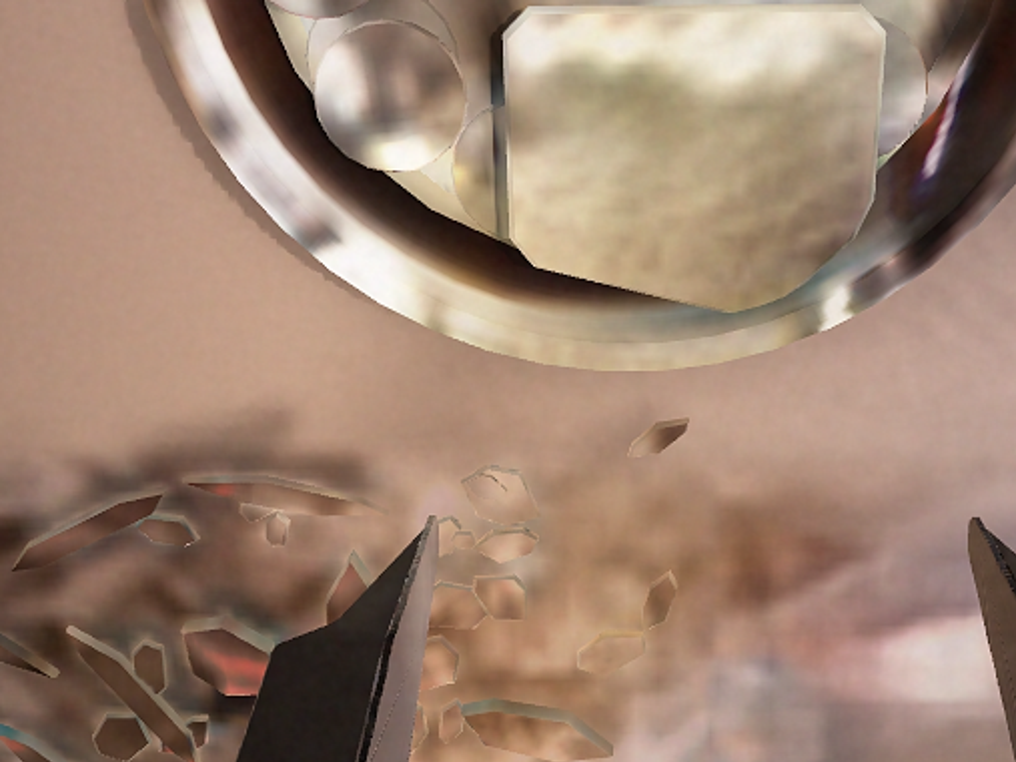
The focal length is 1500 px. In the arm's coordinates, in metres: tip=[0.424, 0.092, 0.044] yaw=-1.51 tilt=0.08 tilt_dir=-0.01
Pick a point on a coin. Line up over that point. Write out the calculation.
Coin: at (403, 97)
Going straight down, the gripper lands at: (683, 296)
Gap right in the image ≈ -0.045 m
Gap up in the image ≈ 0.034 m
Image right, in the arm's axes = (cos(yaw), sin(yaw)) = (cos(-1.51), sin(-1.51)) = (0.061, -0.998)
Image up, in the arm's axes = (-sin(yaw), cos(yaw)) = (0.998, 0.061)
Move = gap right × image right + gap up × image up = -0.045 × (0.061, -0.998) + 0.034 × (0.998, 0.061) = (0.031, 0.047) m
New position = tip + move = (0.424, 0.092) + (0.031, 0.047) = (0.455, 0.139) m
Length of the move = √(0.031² + 0.047²) = 0.056 m
Lined up to begin with (within 0.02 m)? 0.056 ≥ 0.02, so no
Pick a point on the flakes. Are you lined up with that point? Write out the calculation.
Flakes: at (173, 726)
Going straight down, the gripper lands at: (683, 296)
Gap right in the image ≈ -0.105 m
Gap up in the image ≈ -0.103 m
Image right, in the arm's axes = (cos(yaw), sin(yaw)) = (cos(-1.51), sin(-1.51)) = (0.061, -0.998)
Image up, in the arm's axes = (-sin(yaw), cos(yaw)) = (0.998, 0.061)
Move = gap right × image right + gap up × image up = -0.105 × (0.061, -0.998) + (-0.103) × (0.998, 0.061) = (-0.109, 0.099) m
New position = tip + move = (0.424, 0.092) + (-0.109, 0.099) = (0.315, 0.191) m
Length of the move = √((-0.109)² + 0.099²) = 0.147 m
Lined up (within 0.02 m)? 0.147 ≥ 0.02, so no
